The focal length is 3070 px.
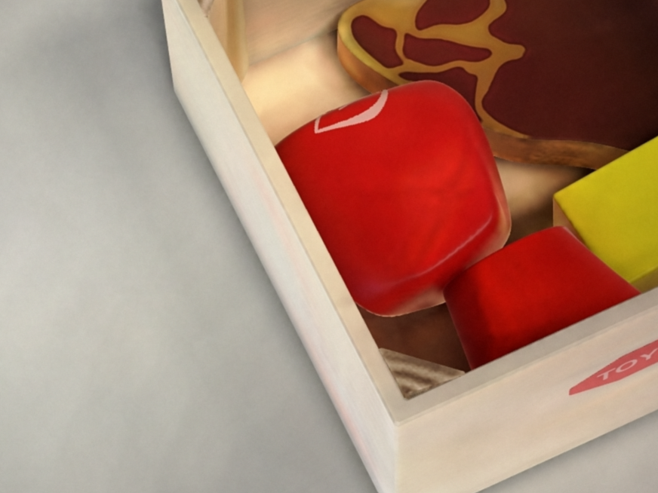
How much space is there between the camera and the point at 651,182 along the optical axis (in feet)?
2.381

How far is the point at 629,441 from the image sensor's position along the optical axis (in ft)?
2.411

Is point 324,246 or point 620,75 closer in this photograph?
point 324,246

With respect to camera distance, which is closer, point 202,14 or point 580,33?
point 202,14

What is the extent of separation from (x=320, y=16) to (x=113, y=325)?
0.095m

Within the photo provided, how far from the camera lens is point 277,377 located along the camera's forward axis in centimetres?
74.5

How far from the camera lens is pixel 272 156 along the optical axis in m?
0.699

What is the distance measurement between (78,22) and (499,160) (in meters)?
0.116

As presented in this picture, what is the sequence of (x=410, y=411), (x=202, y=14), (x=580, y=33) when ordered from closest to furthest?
(x=410, y=411), (x=202, y=14), (x=580, y=33)

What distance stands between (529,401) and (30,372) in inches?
5.09

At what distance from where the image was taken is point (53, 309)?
754mm

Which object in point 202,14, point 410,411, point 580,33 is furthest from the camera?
point 580,33

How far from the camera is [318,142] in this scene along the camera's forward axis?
0.717m

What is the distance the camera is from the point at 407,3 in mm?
771

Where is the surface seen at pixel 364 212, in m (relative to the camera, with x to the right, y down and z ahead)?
(0.008, -0.008, 0.710)

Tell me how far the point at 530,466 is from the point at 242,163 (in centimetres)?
10.0

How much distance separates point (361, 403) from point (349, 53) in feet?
0.354

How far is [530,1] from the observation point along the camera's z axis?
77.0 centimetres

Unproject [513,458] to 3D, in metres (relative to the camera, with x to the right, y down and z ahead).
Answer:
(0.043, 0.050, 0.721)

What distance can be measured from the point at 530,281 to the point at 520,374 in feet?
0.099

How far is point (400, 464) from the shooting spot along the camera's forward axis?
690 millimetres

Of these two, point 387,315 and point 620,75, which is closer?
point 387,315

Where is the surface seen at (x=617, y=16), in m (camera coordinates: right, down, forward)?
(0.072, -0.057, 0.766)
